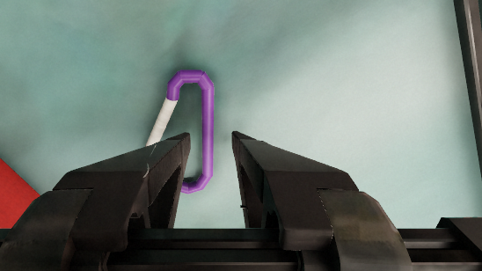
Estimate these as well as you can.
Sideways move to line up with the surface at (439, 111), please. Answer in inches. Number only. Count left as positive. -5.4
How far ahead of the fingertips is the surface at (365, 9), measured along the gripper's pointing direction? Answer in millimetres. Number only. 15
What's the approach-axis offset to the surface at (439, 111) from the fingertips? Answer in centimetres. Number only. 1.5
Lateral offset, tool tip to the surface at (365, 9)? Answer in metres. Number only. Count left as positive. -0.078
